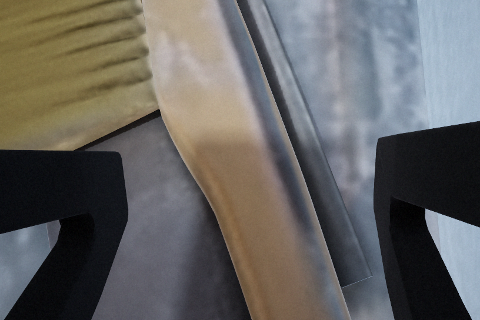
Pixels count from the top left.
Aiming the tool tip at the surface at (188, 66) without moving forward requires 2.6 cm to the left and 1.0 cm up.
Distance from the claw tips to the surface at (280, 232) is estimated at 4.6 cm.
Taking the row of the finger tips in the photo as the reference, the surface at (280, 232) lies below it.
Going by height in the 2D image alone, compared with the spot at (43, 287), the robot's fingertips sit higher.
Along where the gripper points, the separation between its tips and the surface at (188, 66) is 6.7 cm.
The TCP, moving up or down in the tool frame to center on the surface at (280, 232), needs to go 3.1 cm down.
